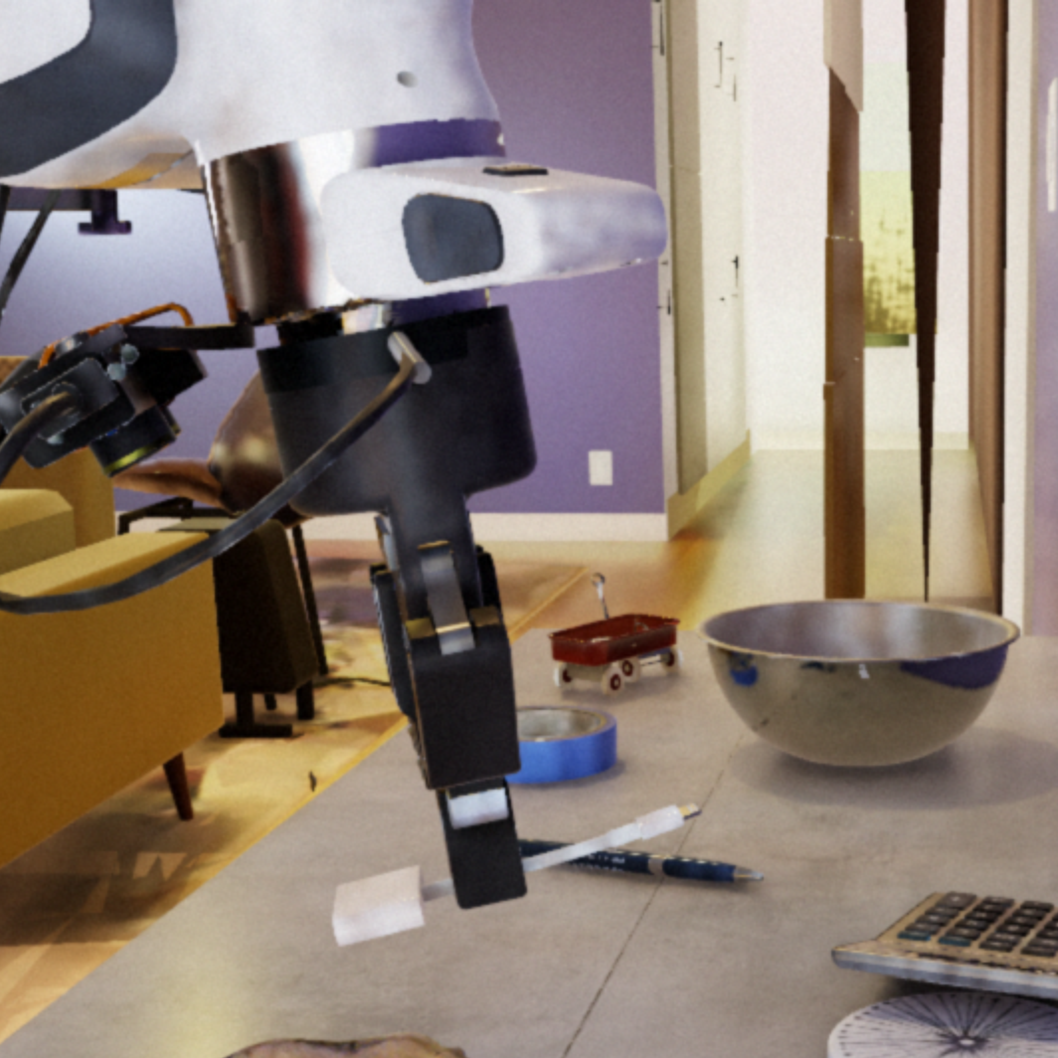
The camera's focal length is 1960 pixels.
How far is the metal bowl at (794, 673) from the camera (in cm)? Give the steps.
Actual size ≈ 16.6 cm
Edges: (717, 682), (999, 682)
Size in the image = 999 - 717 = 282 px
Distance from the camera = focal length * actual size / size in the image = 1960 * 16.6 / 282 = 115.4 cm
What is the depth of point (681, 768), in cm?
116.2
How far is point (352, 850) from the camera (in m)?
1.007
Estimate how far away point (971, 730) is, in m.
1.249
